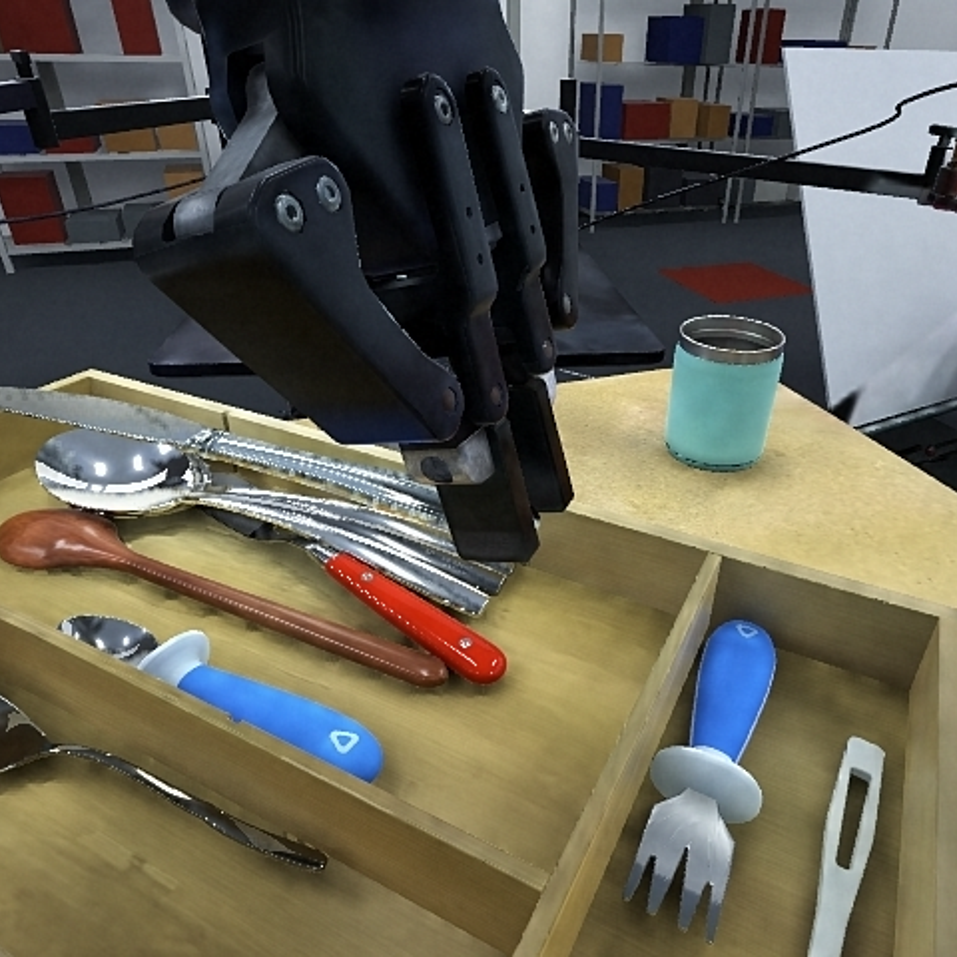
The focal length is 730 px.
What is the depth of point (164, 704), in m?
0.207
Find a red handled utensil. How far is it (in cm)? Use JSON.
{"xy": [443, 642], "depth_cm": 26.3}
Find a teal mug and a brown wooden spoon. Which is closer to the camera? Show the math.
Teal mug: at (712, 427), depth ≈ 61.2 cm
Brown wooden spoon: at (66, 527), depth ≈ 31.7 cm
Compare the depths: 31.7 < 61.2
Answer: brown wooden spoon
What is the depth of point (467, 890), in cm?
17.7
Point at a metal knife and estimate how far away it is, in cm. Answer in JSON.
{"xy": [118, 417], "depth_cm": 24.7}
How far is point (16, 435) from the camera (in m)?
0.374
